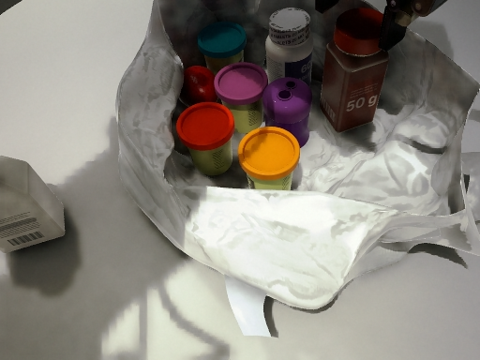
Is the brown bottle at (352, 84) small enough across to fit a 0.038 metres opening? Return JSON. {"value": false}
